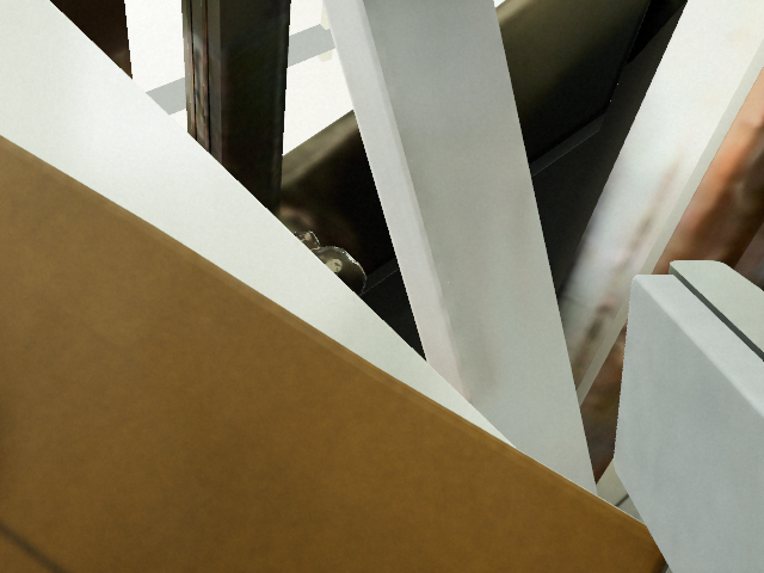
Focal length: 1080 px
[INFO] the surface at (411, 534) lateral side vs the fingertips: Right.
[INFO] lateral correction for the surface at (109, 129): Left by 40 millimetres.
[INFO] fingers to the surface at (109, 129) forward along the gripper's pointing direction: 141 millimetres.
